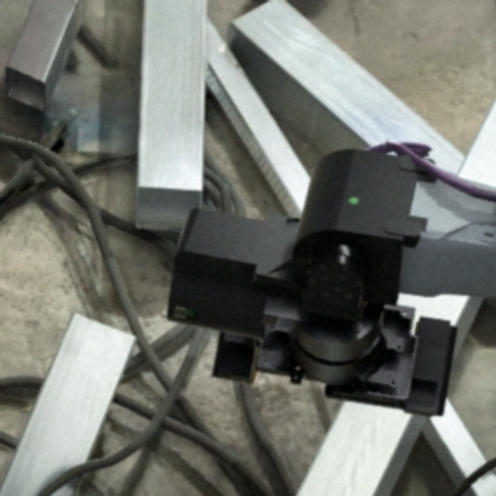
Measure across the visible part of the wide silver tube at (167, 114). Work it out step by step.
Actual span ≈ 4.8 cm
Opposite edges: (140, 114), (204, 116)
Apparent span = √((204 − 140)² + (116 − 114)²) = 64 px
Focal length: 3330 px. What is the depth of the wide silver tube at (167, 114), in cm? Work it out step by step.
Depth = focal length × actual span ÷ apparent span = 3330 × 4.8 ÷ 64 = 249.8 cm
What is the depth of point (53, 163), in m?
2.52
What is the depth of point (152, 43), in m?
2.54
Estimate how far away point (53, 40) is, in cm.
257.5
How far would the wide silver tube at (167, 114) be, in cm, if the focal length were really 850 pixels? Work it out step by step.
Depth = focal length × actual span ÷ apparent span = 850 × 4.8 ÷ 64 = 63.8 cm
